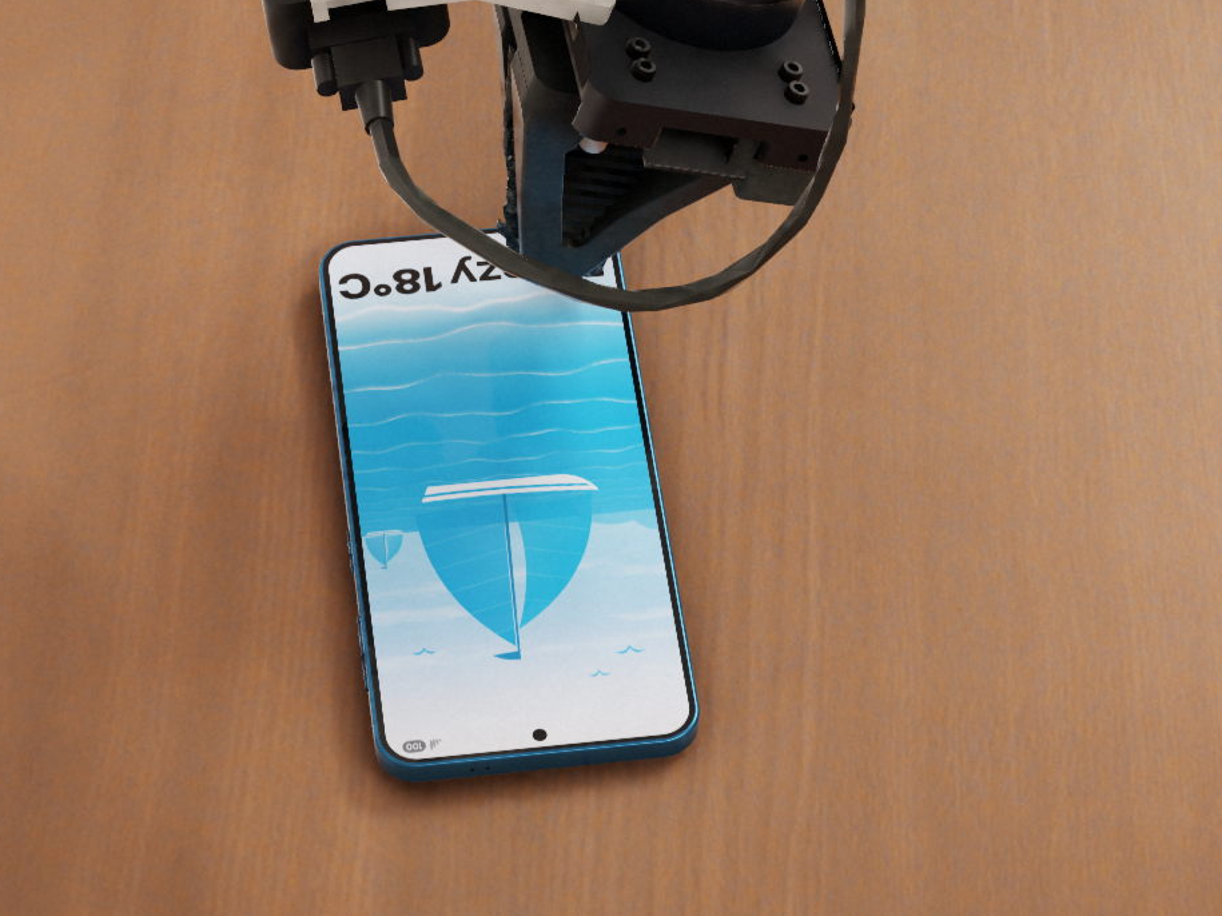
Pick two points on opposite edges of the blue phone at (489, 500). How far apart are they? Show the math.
True span: about 7.6 cm
Opposite edges: (347, 518), (659, 480)
Apparent span = sqrt((659 - 347)^2 + (518 - 480)^2) = 314 px
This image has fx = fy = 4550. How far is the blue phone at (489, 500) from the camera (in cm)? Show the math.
Depth = focal length * true span / apparent span = 4550 * 7.6 / 314 = 110.1 cm
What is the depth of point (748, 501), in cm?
110.5
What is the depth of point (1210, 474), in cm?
110.7
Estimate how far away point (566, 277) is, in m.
0.99
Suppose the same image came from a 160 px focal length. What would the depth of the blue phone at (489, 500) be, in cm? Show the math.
Depth = focal length * true span / apparent span = 160 * 7.6 / 314 = 3.9 cm
